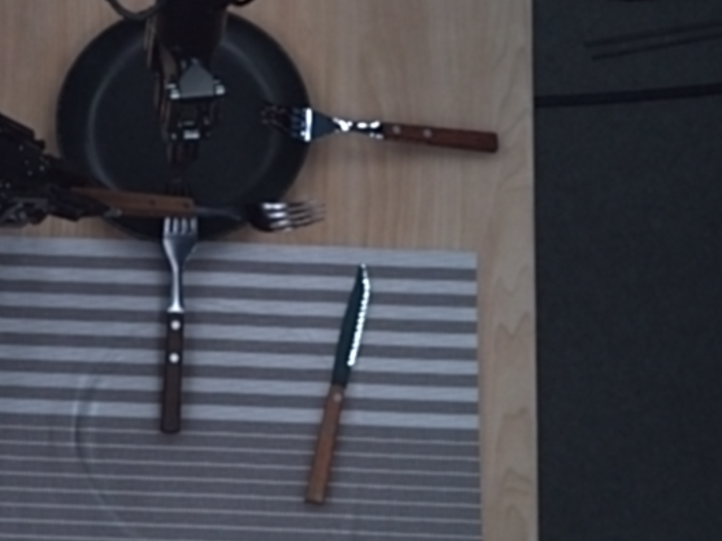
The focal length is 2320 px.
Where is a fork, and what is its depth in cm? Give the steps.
Position in the image: (467, 141)
Endpoints: (265, 117), (497, 149)
Size in the image = sqrt((497 - 265)^2 + (149 - 117)^2) = 234 px
Physical size: about 19.7 cm
Distance = focal length * physical size / size in the image = 2320 * 19.7 / 234 = 195.3 cm
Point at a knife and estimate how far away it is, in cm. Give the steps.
Position in the image: (352, 332)
Endpoints: (313, 503), (363, 267)
Size in the image = sqrt((363 - 313)^2 + (503 - 267)^2) = 241 px
Physical size: about 20.3 cm
Distance = focal length * physical size / size in the image = 2320 * 20.3 / 241 = 195.4 cm
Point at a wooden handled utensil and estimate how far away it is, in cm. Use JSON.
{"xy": [259, 222], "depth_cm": 175.4}
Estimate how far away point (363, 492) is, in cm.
184.5
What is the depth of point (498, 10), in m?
1.97
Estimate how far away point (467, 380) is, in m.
1.87
